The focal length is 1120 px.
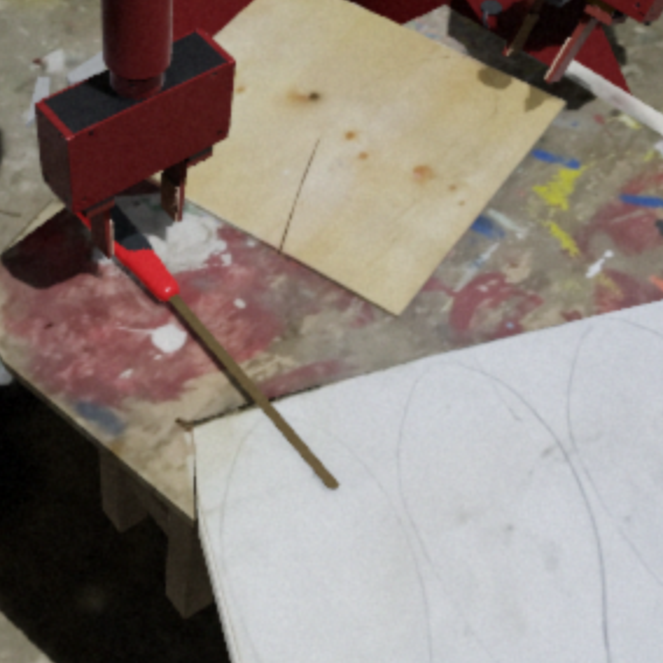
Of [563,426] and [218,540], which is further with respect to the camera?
[563,426]

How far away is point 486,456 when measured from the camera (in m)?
0.845

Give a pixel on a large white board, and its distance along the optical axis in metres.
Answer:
(484, 661), 0.763 metres

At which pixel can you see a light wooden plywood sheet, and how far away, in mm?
[316,159], 1018 mm

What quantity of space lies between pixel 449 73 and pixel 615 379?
1.214ft

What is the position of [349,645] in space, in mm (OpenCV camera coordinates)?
(12, 214, 759)

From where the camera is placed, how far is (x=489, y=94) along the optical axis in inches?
43.22

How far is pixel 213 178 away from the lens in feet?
3.242

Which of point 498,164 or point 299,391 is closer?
point 299,391

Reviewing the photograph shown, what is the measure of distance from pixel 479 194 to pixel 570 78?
0.789ft

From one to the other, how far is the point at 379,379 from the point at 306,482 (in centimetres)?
10.4

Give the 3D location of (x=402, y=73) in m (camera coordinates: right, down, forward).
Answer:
(0.064, -0.241, 1.101)

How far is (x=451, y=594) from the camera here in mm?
786

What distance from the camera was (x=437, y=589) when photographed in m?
0.787

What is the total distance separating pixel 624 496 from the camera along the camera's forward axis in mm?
839

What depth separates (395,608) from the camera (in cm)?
77.7

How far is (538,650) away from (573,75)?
63.5 cm

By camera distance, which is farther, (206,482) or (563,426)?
(563,426)

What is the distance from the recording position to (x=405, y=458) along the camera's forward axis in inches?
32.98
